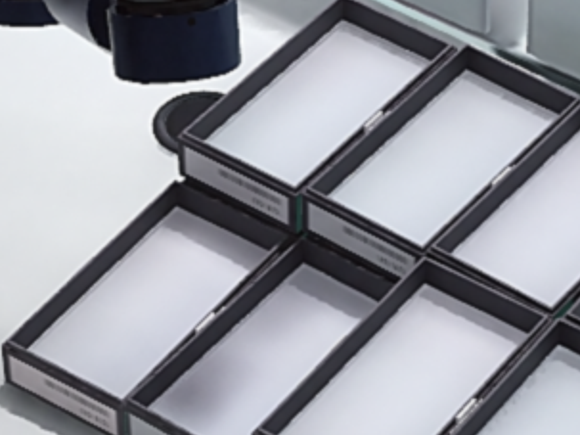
Question: I'm wondering how far the open box located at (75, 336) is from the point at (401, 384).
A: 3.9ft B: 1.8ft C: 0.8ft
Answer: C

Question: Guess how far the point at (401, 384) is from the lens.
A: 14.6ft B: 7.1ft
Answer: B

Question: Estimate, in the real 3D scene, the distance from the point at (387, 20) to the point at (215, 131).
A: 0.3ft B: 0.5ft
Answer: B

